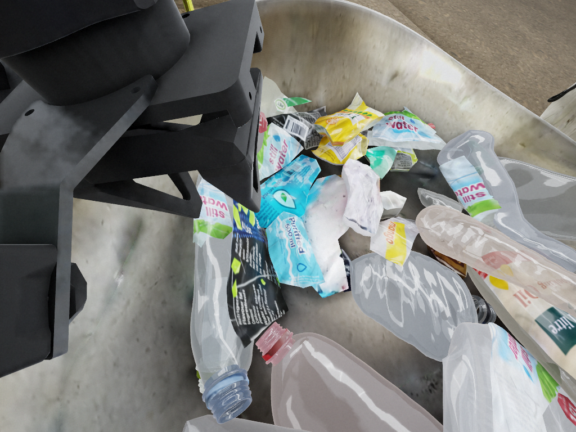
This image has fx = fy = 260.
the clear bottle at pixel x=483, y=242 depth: 26.3 centimeters.
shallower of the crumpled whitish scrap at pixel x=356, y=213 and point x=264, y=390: Point x=264, y=390.
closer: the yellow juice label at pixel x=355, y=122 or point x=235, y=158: Point x=235, y=158.
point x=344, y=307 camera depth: 27.3 centimeters.
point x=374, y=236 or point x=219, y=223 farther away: Point x=374, y=236.
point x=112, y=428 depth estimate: 16.5 centimeters.
